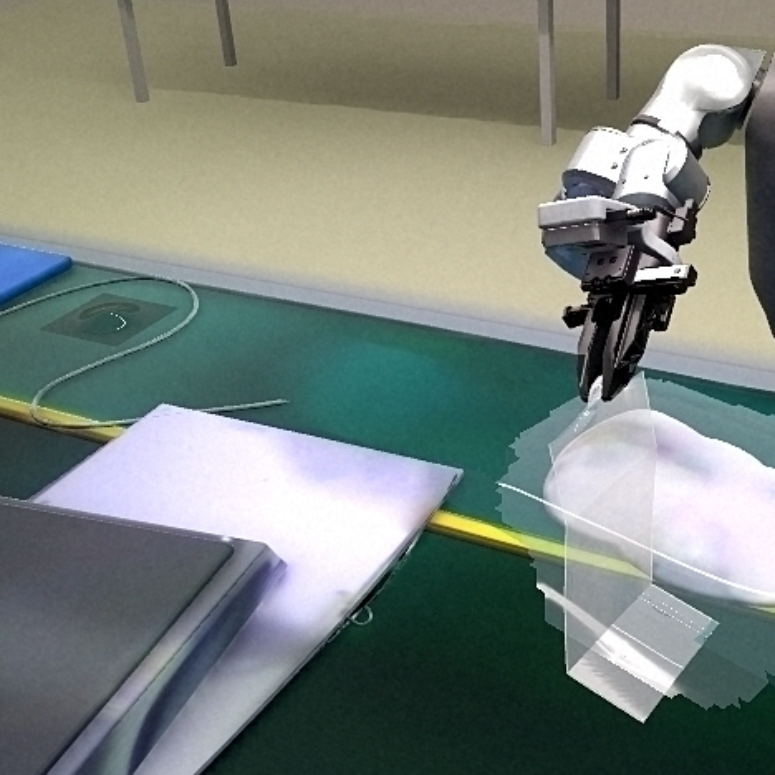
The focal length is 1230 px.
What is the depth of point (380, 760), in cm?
82.4
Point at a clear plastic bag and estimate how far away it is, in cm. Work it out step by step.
Position in the image: (620, 454)
Edges: (596, 379), (623, 710)
Apparent size = √((623 − 596)² + (710 − 379)²) = 332 px
Real size ≈ 23.3 cm
Depth = focal length × real size / apparent size = 1230 × 23.3 / 332 = 86.3 cm
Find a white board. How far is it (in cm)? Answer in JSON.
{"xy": [325, 484], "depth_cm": 110.6}
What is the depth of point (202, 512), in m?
1.08
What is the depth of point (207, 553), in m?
0.92
